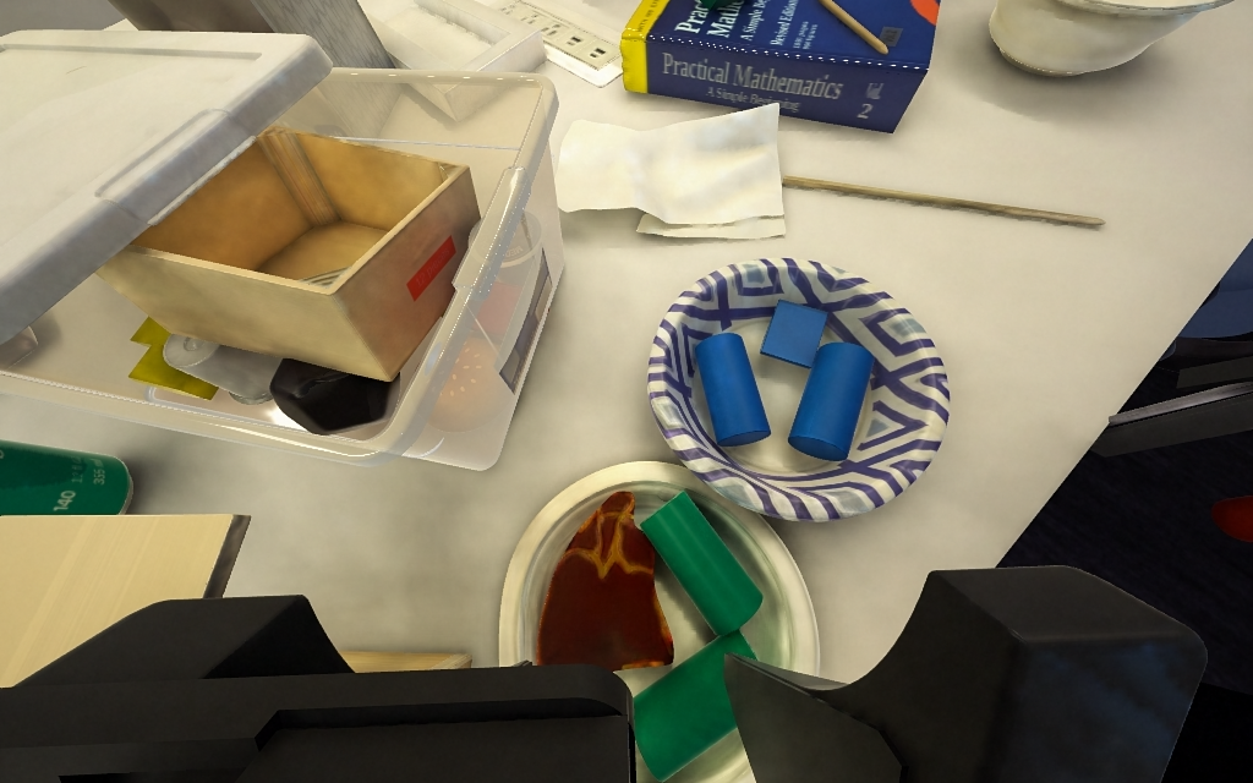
Question: How much jaw opening does the small blue block at pixel (797, 338) require (metres)?
Answer: 0.031

Question: In the real world, how long is the blue cylinder block at pixel (742, 412) (metres)?
Answer: 0.064

Question: Give me the width of the blue cylinder block at pixel (742, 412), please. (Unit: metres)
Answer: 0.028

